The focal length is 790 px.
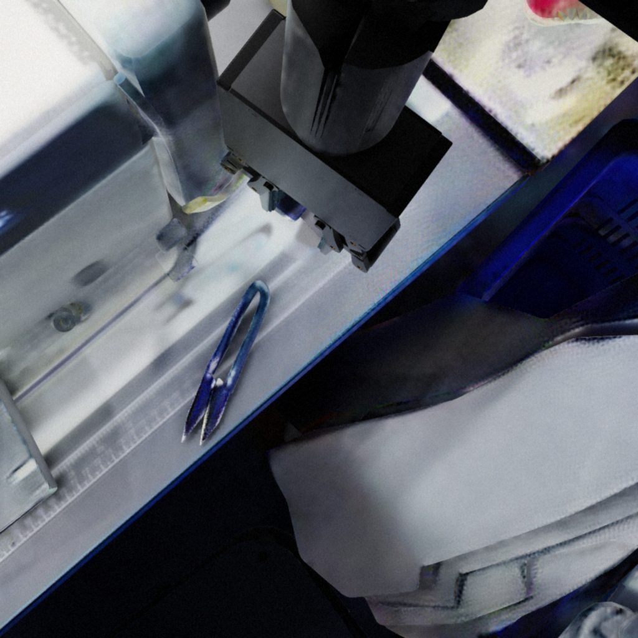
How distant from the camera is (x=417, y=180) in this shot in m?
0.322

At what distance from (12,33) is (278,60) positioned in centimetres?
13.1

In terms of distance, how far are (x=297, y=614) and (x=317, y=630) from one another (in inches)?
1.29

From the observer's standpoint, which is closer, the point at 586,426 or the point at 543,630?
the point at 586,426

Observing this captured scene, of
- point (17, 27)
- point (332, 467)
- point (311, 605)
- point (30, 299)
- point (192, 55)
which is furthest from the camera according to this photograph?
point (311, 605)

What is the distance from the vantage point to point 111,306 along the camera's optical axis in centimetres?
57.6

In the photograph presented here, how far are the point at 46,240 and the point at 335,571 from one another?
0.423 m

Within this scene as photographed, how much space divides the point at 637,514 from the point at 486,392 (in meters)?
0.163

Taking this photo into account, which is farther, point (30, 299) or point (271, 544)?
point (271, 544)

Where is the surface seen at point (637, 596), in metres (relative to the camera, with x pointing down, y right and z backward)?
(0.242, 0.278, -0.687)

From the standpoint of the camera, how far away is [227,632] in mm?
1002

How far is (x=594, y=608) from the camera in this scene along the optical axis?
65.0cm

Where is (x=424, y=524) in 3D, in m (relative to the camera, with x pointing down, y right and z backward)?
(0.180, 0.092, -0.689)

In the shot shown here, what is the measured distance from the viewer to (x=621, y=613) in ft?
2.113

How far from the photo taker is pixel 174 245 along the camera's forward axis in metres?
0.577

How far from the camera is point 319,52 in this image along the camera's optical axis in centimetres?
21.7

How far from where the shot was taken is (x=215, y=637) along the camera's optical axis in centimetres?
100.1
